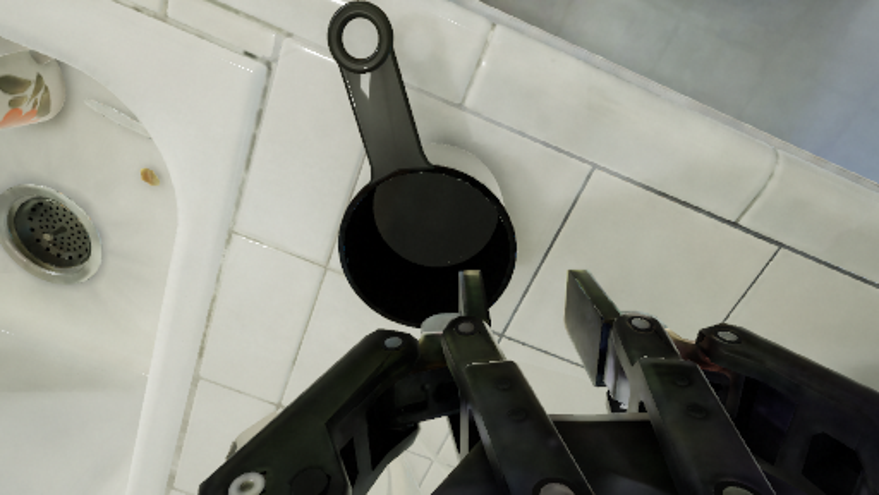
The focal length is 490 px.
> fingers -> point (x=570, y=103): lateral, vertical, depth?
1. left by 1 inch, then down by 2 inches, then forward by 4 inches
2. right by 1 inch, then down by 2 inches, then forward by 4 inches
3. left by 1 inch, then up by 2 inches, then forward by 4 inches
4. right by 1 inch, then up by 2 inches, then forward by 4 inches
4. right by 1 inch, then up by 2 inches, then forward by 4 inches
> From fingertips to the black measuring cup at (x=430, y=227), what's the distance (inches)? A rough figure will do.
4 inches
> Would the gripper have to move left or right to meet point (x=601, y=213)?
1. right
2. left
1. right
> Along the viewing direction, how far away is point (x=601, y=213)?
1. 10 inches
2. 39 inches
3. 5 inches
4. 20 inches
1. 10 inches
> What's the camera's distance to point (x=605, y=250)?
1. 6 inches
2. 11 inches
2. 11 inches
> I need to center on point (x=605, y=250). Shift left or right?
1. right
2. left
1. right
